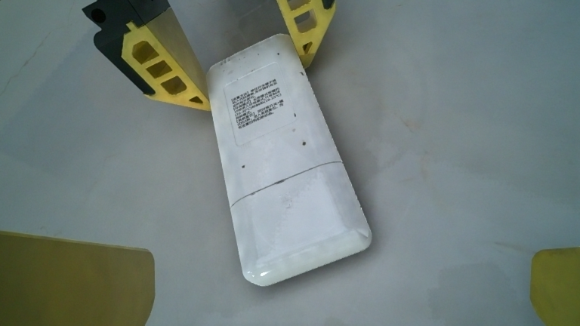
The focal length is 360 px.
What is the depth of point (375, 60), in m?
0.191
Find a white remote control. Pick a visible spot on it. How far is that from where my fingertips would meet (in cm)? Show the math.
Where the fingertips would meet: pixel (338, 277), depth ~ 9.0 cm
White remote control: pixel (257, 133), depth ~ 16.9 cm
Ahead = object depth - fingertip depth = 16.9 - 9.0 = 7.9 cm
Right of the fingertips ~ -2.7 cm
Down from the fingertips ~ -4.3 cm
Straight-line distance = sqrt(ahead**2 + right**2 + down**2) = sqrt(7.9**2 + (-2.7)**2 + (-4.3)**2) = 9.4 cm
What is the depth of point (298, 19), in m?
0.230
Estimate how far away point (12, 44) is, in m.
0.390
